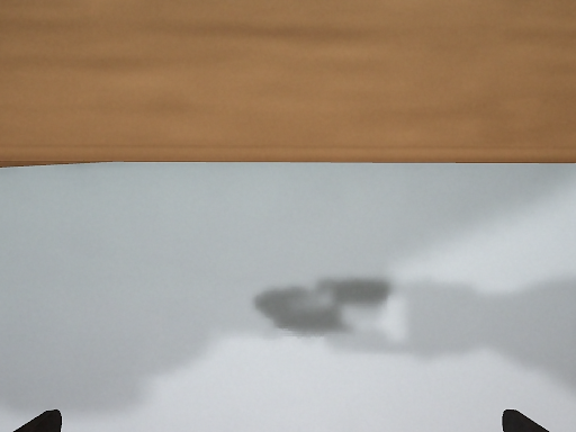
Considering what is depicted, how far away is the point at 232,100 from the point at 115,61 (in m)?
0.019

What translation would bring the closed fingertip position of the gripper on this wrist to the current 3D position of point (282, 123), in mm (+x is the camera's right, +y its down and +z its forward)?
(1, -58, -37)

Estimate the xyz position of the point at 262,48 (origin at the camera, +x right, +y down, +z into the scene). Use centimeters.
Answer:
(-0.4, -2.6, 7.0)

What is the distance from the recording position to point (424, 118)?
7.6cm

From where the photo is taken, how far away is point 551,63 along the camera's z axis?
2.80 inches

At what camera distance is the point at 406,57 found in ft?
0.232

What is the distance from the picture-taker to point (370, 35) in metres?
0.069

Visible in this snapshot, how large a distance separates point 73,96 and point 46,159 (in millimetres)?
14

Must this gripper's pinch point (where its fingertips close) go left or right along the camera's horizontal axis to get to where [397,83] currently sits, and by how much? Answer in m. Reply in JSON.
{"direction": "right", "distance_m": 0.020}

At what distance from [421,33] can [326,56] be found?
1.5cm

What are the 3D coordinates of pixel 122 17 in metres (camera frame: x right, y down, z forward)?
(-0.025, -0.030, 0.067)

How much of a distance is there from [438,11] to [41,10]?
0.197ft

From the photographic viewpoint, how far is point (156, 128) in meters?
0.077

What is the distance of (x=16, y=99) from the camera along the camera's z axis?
0.244 ft

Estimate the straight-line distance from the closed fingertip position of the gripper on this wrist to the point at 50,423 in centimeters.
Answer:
5.3

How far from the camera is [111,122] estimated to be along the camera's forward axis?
7.7 centimetres

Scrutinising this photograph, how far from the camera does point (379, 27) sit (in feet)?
0.223

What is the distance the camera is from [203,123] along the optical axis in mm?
77

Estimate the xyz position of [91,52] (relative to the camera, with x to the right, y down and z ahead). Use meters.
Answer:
(-0.031, -0.026, 0.070)

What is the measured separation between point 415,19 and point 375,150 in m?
0.022
